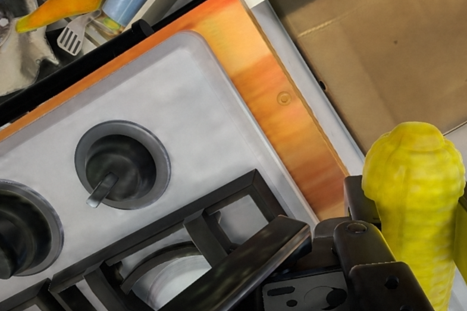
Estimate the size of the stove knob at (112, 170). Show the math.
True size ≈ 3.3 cm
Opposite edges: (85, 171), (156, 170)
Apparent size = √((156 − 85)² + (171 − 170)²) = 71 px
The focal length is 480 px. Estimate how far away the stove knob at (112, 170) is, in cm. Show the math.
Distance from the camera = focal length × true size ÷ apparent size = 480 × 3.3 ÷ 71 = 22.3 cm
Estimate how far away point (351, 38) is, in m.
0.323
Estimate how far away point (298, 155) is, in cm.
25.9
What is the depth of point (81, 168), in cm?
24.9
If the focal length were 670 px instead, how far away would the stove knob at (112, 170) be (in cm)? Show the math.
Distance from the camera = focal length × true size ÷ apparent size = 670 × 3.3 ÷ 71 = 31.1 cm
